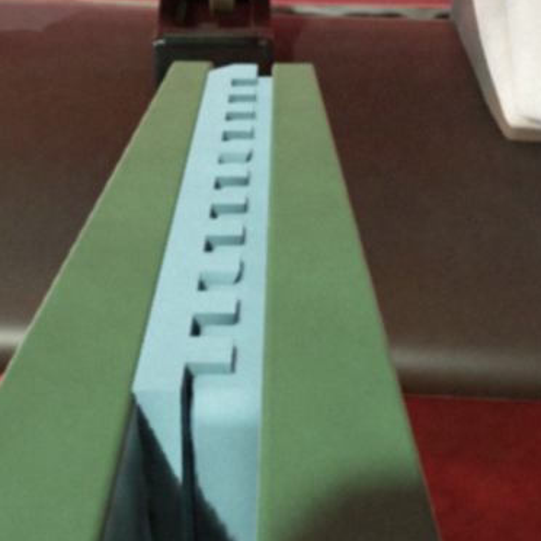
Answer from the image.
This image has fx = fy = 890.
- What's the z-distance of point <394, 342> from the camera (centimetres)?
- 53.3 cm.
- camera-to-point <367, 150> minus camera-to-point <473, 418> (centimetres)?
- It's 8.4 cm deeper.
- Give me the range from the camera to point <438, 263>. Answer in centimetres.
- Estimated at 56.4 cm.
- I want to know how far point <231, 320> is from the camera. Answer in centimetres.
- Somewhere near 4.2 cm.
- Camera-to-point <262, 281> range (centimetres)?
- Somewhere near 4.6 cm.
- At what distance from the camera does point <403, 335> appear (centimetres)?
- It's roughly 53.5 cm from the lens.
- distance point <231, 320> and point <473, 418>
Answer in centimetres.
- About 53.3 cm, straight-line.
